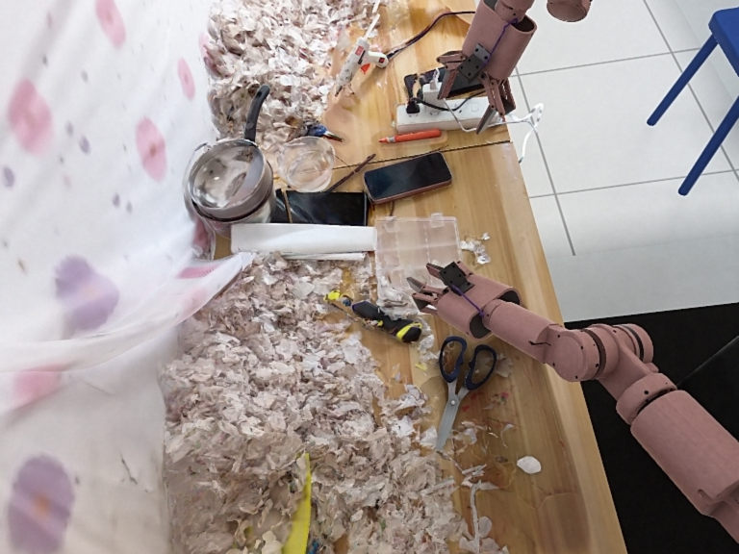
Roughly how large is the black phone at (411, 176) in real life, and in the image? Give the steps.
Actual size: about 16.1 cm
Edges: (367, 189), (448, 166)
Size in the image = sqrt((448 - 367)^2 + (189 - 166)^2) = 84 px
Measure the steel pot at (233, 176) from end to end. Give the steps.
Actual size: about 14.5 cm
Edges: (191, 199), (266, 161)
Size in the image = sqrt((266 - 191)^2 + (199 - 161)^2) = 84 px
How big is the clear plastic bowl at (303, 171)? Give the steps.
Actual size: about 11.7 cm
Edges: (306, 136), (306, 194)
Size in the image = 194 - 136 = 58 px
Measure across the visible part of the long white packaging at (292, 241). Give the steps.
Actual size: about 25.8 cm
Edges: (230, 241), (376, 241)
Size in the image = 376 - 230 = 146 px
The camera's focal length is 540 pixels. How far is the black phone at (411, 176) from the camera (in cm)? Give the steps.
Distance from the camera = focal length * actual size / size in the image = 540 * 16.1 / 84 = 103.5 cm
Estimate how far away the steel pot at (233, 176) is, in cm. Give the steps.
Distance from the camera = focal length * actual size / size in the image = 540 * 14.5 / 84 = 93.2 cm
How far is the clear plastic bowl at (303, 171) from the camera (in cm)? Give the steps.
Distance from the camera = focal length * actual size / size in the image = 540 * 11.7 / 58 = 108.9 cm
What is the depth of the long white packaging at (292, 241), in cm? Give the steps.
Distance from the camera = focal length * actual size / size in the image = 540 * 25.8 / 146 = 95.4 cm
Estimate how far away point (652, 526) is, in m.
1.080
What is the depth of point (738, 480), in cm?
45.4
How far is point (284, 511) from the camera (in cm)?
72.5
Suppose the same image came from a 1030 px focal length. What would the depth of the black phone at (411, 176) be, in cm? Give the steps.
Distance from the camera = focal length * actual size / size in the image = 1030 * 16.1 / 84 = 197.4 cm
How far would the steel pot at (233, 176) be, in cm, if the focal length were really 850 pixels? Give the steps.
Distance from the camera = focal length * actual size / size in the image = 850 * 14.5 / 84 = 146.7 cm
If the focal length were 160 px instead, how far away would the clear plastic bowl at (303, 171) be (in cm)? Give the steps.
Distance from the camera = focal length * actual size / size in the image = 160 * 11.7 / 58 = 32.3 cm
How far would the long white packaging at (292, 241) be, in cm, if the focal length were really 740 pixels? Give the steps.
Distance from the camera = focal length * actual size / size in the image = 740 * 25.8 / 146 = 130.8 cm
